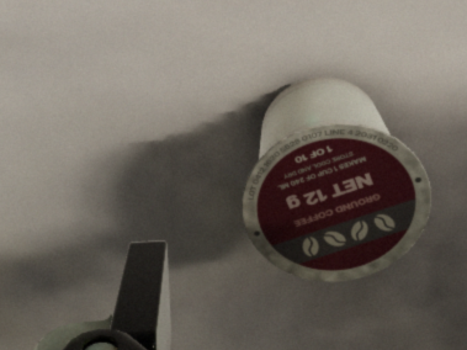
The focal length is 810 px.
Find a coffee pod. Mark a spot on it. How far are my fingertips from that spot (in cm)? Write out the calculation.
Where the fingertips would meet: at (354, 260), depth ≈ 16.9 cm
Coffee pod: at (338, 173), depth ≈ 21.2 cm
Forward = object depth - fingertip depth = 21.2 - 16.9 = 4.3 cm
Right of the fingertips ≈ 0.4 cm
Down from the fingertips ≈ -1.6 cm
Straight-line distance = √(forward² + right² + down²) = √(4.3² + 0.4² + (-1.6)²) = 4.6 cm
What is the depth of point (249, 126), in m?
0.258
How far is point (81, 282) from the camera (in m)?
0.290
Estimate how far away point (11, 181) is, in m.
0.271
